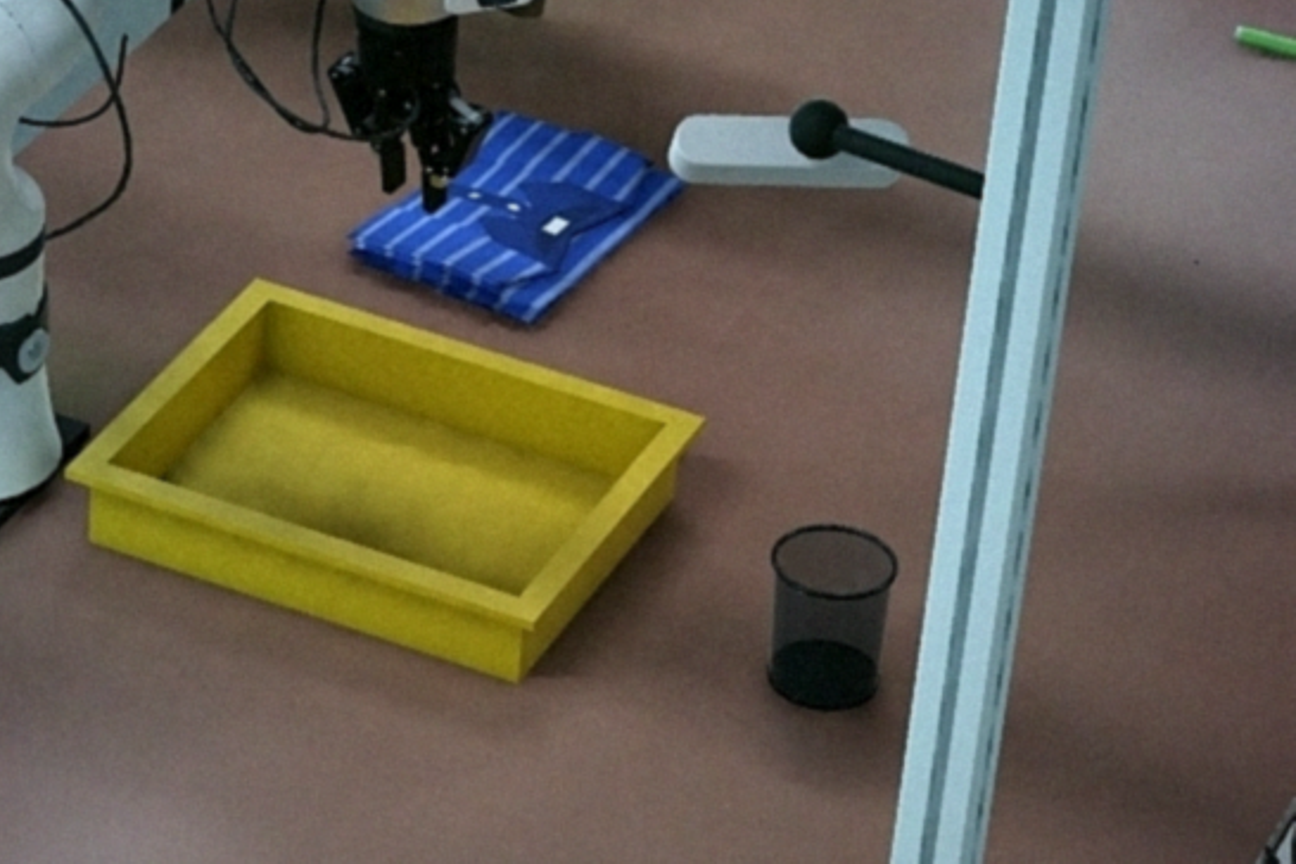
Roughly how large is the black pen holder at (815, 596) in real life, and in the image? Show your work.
Real size ≈ 13.2 cm
Edges: (829, 711), (836, 525)
Size in the image = sqrt((836 - 829)^2 + (711 - 525)^2) = 186 px
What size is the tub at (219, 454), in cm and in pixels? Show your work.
Real size ≈ 37.5 cm
Edges: (140, 395), (625, 555)
Size in the image = sqrt((625 - 140)^2 + (555 - 395)^2) = 511 px
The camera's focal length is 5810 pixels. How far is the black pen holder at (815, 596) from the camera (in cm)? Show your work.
Distance from the camera = focal length * real size / size in the image = 5810 * 13.2 / 186 = 412.3 cm
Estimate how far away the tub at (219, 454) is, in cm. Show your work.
Distance from the camera = focal length * real size / size in the image = 5810 * 37.5 / 511 = 426.4 cm
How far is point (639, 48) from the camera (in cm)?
486.7
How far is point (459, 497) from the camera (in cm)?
428.4
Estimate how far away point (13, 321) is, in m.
4.159
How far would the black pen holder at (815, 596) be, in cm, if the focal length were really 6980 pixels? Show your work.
Distance from the camera = focal length * real size / size in the image = 6980 * 13.2 / 186 = 495.4 cm
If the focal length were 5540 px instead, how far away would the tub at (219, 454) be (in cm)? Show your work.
Distance from the camera = focal length * real size / size in the image = 5540 * 37.5 / 511 = 406.6 cm
